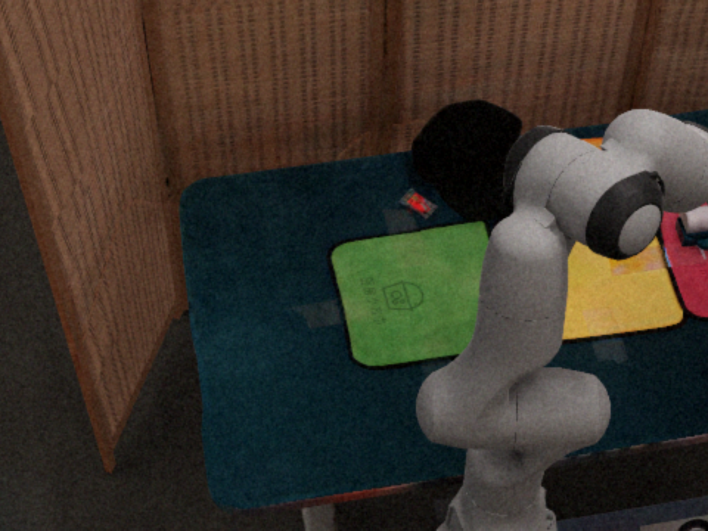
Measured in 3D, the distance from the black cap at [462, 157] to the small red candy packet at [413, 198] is 12 cm.
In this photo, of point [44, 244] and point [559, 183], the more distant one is point [44, 244].
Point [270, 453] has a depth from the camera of 219 cm.
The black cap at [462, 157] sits 249 cm from the camera.
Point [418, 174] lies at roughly 257 cm from the camera.
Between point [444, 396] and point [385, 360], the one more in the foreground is point [444, 396].
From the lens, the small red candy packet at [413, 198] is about 251 cm away.
